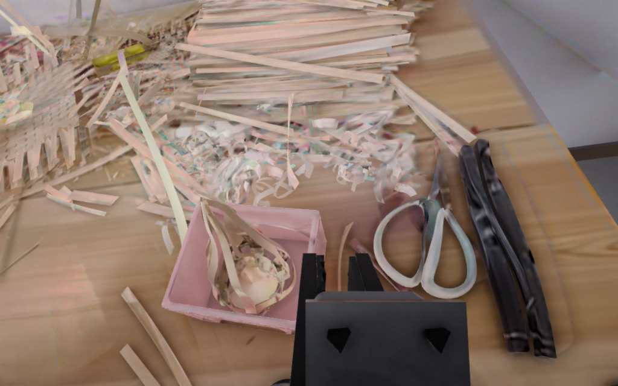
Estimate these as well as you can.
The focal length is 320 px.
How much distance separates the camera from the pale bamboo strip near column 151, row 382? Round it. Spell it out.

twenty-six centimetres

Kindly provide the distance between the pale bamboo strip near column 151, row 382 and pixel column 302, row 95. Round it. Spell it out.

thirty-three centimetres

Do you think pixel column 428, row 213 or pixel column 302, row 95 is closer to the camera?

pixel column 428, row 213

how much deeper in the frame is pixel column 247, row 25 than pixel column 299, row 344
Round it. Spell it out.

thirty-eight centimetres

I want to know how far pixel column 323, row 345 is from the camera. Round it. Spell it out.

five centimetres

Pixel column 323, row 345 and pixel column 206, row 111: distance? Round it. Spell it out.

forty centimetres

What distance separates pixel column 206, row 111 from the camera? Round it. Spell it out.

forty-one centimetres

